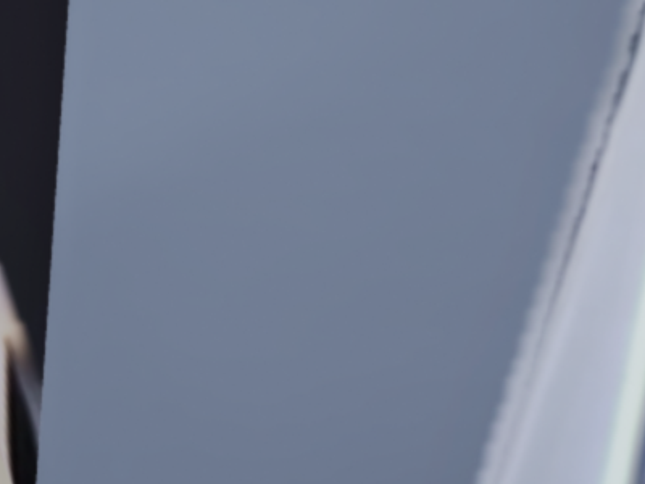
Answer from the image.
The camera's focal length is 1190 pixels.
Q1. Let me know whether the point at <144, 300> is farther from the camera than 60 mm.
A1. Yes.

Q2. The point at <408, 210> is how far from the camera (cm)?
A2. Around 12.2 cm.

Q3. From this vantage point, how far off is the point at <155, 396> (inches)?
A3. It's about 5.0 in away.

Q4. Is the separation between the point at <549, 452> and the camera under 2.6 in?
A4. No.

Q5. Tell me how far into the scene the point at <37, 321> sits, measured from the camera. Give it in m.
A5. The point at <37, 321> sits about 0.134 m away.

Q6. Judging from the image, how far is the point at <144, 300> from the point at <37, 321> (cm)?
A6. About 1.7 cm apart.

